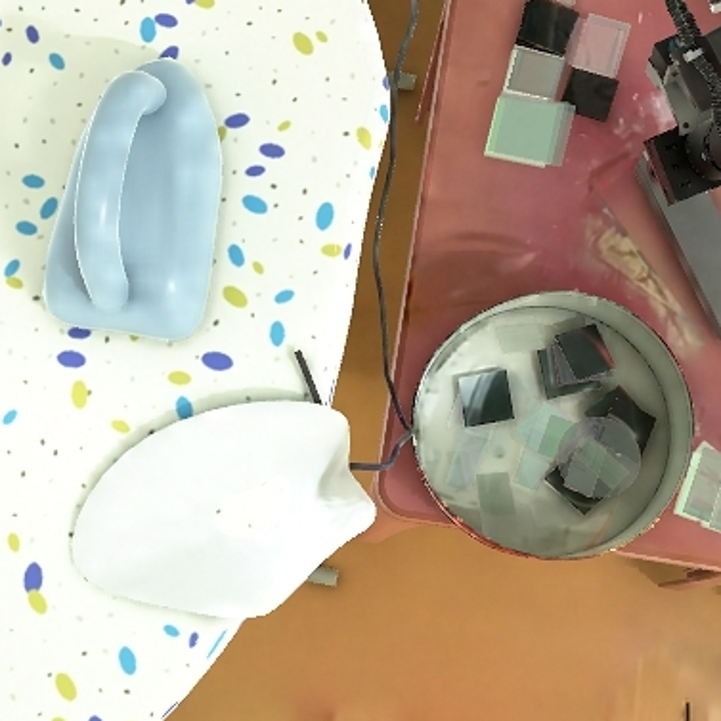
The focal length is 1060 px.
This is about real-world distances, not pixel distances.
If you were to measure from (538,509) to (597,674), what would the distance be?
63.2 cm

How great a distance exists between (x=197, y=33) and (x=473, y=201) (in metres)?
0.400

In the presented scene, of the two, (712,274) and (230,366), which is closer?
(230,366)

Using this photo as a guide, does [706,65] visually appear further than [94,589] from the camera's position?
Yes

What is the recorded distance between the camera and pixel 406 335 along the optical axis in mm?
1139

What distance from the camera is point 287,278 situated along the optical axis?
0.832 meters

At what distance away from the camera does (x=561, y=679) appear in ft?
5.266

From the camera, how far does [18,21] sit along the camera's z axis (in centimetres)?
88.0

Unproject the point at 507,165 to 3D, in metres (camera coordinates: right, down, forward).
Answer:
(0.160, -0.213, 1.173)

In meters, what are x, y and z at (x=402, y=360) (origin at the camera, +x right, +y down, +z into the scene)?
(0.044, 0.000, 1.134)

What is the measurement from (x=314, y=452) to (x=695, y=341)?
1.687 feet

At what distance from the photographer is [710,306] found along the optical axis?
3.660 feet

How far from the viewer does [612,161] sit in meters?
1.171

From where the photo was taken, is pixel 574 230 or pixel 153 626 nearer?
pixel 153 626

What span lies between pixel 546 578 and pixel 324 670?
1.199 feet

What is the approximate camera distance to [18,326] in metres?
0.830

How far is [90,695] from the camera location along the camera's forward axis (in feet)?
2.541
